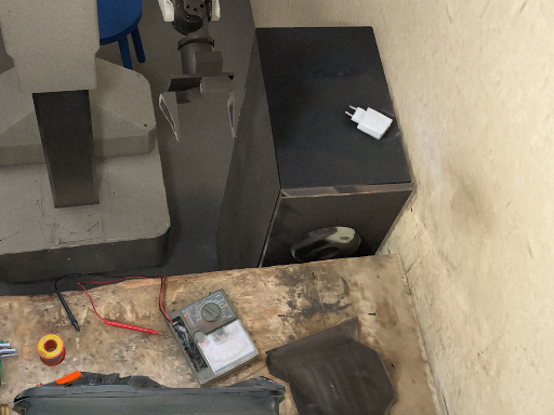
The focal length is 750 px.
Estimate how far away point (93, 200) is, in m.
2.090
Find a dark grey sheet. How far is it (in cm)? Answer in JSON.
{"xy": [347, 386], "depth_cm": 141.5}
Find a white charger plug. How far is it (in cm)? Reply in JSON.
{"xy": [365, 122], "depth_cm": 147.3}
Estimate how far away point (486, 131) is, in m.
1.183
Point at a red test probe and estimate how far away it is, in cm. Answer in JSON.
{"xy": [128, 326], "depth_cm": 140.6}
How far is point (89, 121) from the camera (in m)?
1.781
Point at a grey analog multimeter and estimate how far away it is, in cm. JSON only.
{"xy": [201, 330], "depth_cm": 140.0}
